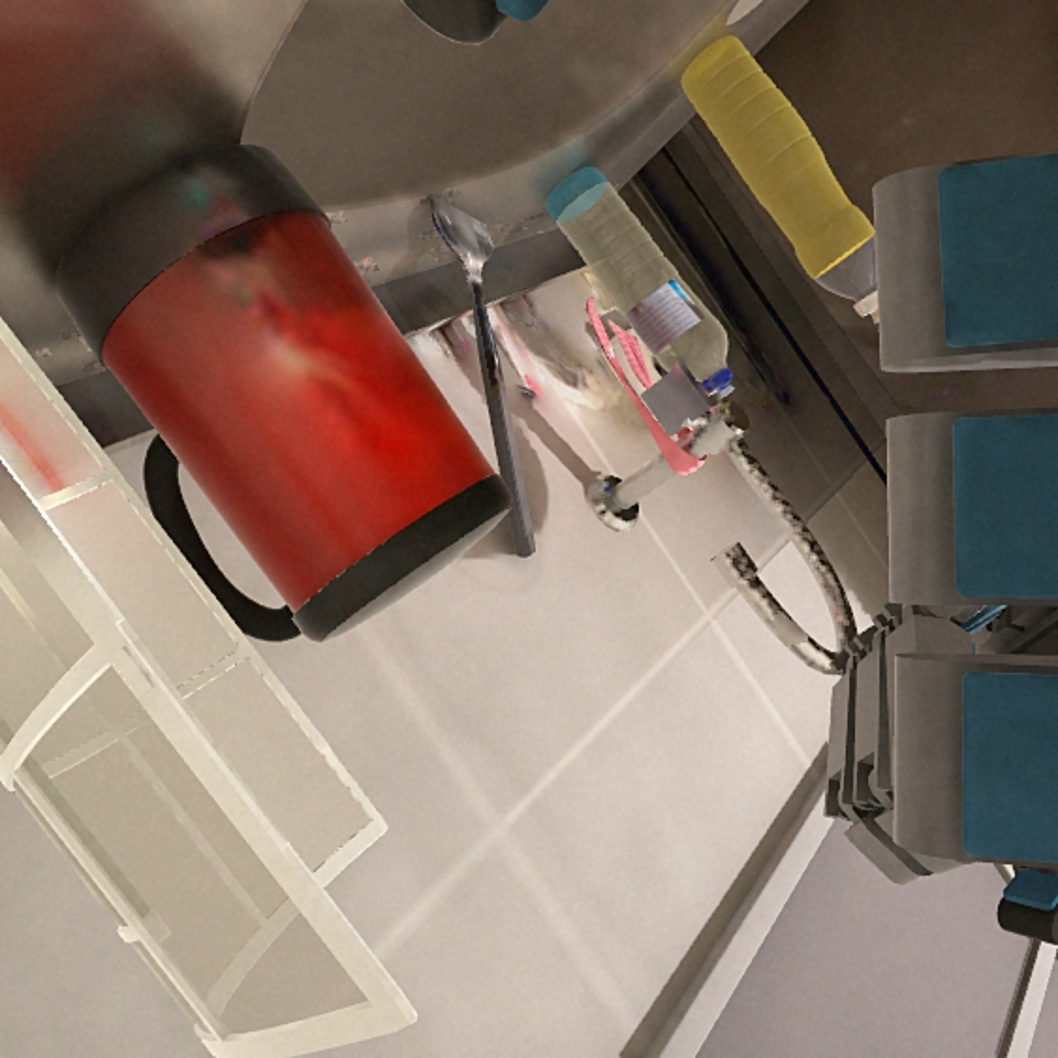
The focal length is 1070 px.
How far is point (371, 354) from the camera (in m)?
0.496
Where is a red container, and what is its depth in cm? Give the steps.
Location: (322, 369)
Endpoints: (125, 192), (364, 556)
Size in pixels = √((364 - 125)² + (556 - 192)²) = 435 px
True size ≈ 19.4 cm
Distance from the camera = focal length · true size / size in pixels = 1070 · 19.4 / 435 = 47.7 cm
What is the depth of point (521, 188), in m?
0.840
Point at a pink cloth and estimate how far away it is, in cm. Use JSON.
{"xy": [683, 468], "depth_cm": 84.7}
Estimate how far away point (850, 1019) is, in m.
0.825
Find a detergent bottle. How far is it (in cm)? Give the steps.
Location: (669, 303)
Endpoints: (561, 180), (713, 373)
Size in pixels = √((713 - 561)² + (373 - 180)²) = 246 px
True size ≈ 20.4 cm
Distance from the camera = focal length · true size / size in pixels = 1070 · 20.4 / 246 = 88.7 cm
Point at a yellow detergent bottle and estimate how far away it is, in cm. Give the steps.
Location: (775, 171)
Endpoints: (704, 49), (870, 293)
Size in pixels = √((870 - 704)² + (293 - 49)²) = 295 px
True size ≈ 22.6 cm
Distance from the camera = focal length · true size / size in pixels = 1070 · 22.6 / 295 = 82.0 cm
